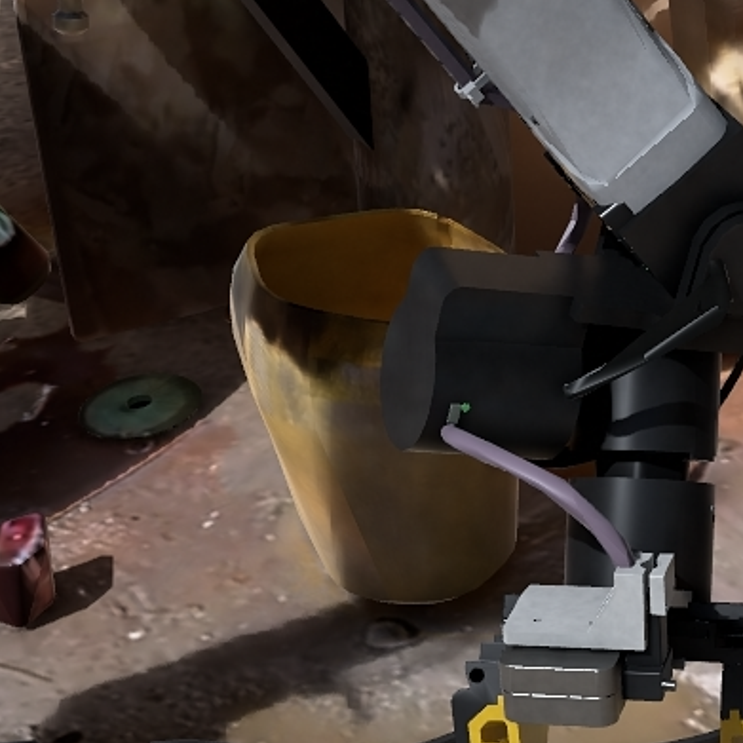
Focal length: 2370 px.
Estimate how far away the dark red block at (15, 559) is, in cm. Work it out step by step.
Physical size: about 5.7 cm
Endpoints: (11, 519), (23, 626)
Apparent size = sqrt((23 - 11)^2 + (626 - 519)^2) = 108 px
Depth = focal length * physical size / apparent size = 2370 * 5.7 / 108 = 125.1 cm
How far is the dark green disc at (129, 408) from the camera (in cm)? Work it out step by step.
Physical size: about 7.4 cm
Endpoints: (77, 419), (201, 394)
Apparent size = sqrt((201 - 77)^2 + (419 - 394)^2) = 126 px
Depth = focal length * physical size / apparent size = 2370 * 7.4 / 126 = 139.2 cm
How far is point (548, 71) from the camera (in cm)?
79.6
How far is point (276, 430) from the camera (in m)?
1.18
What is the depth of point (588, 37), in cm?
79.5
